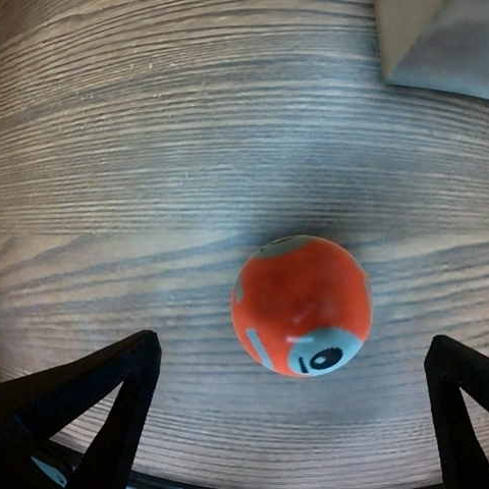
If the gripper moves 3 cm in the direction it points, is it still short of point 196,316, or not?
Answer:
yes
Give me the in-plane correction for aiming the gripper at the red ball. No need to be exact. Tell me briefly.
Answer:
Correction is 0 cm to the right and 1 cm up.
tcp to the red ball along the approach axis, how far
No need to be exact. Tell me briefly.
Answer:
Around 1 cm forward.
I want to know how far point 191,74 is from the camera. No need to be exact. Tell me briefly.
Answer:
It's 14 cm away.
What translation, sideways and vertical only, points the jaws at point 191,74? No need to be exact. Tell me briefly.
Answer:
About 6 cm to the left and 10 cm up.
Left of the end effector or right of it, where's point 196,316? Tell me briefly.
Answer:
Left, judging by the image.
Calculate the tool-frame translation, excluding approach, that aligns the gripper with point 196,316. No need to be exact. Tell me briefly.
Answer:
You'd move 5 cm to the left and 3 cm down.
